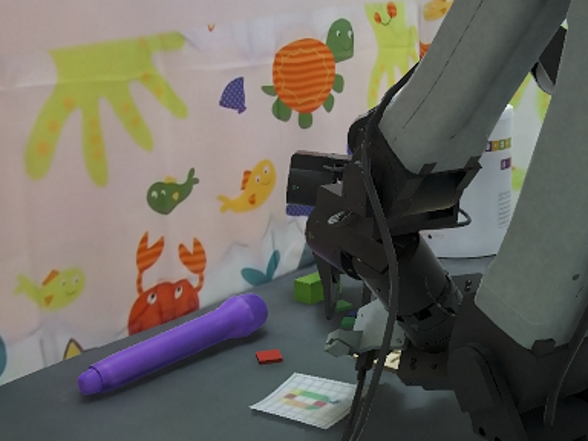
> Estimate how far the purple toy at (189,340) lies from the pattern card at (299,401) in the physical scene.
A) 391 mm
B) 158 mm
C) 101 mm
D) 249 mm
B
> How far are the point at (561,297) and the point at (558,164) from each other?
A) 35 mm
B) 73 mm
B
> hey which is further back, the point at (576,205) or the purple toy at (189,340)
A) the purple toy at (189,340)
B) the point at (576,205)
A
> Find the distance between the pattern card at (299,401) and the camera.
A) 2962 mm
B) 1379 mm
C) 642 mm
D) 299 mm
C
